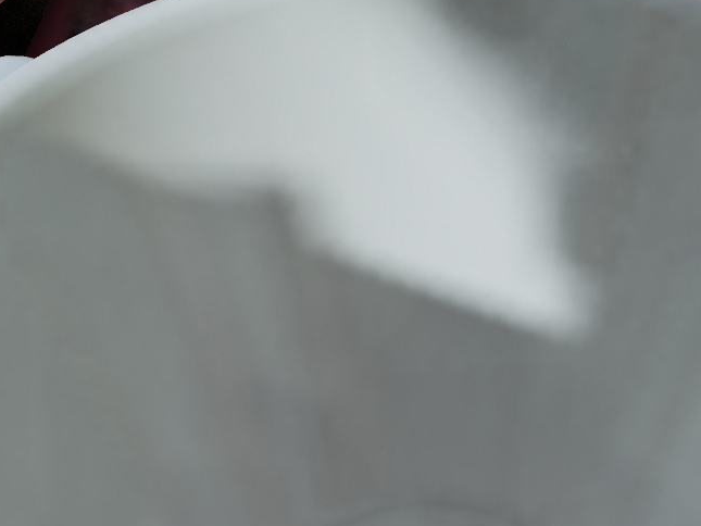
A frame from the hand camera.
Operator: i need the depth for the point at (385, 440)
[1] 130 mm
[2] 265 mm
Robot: 1
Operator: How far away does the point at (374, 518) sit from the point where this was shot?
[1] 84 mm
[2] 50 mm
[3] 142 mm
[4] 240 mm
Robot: 3
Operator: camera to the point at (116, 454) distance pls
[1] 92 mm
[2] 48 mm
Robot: 1
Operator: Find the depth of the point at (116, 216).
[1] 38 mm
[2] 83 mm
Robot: 2
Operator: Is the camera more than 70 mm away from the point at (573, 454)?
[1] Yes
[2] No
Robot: 1
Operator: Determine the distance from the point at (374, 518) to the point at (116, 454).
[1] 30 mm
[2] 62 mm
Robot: 2
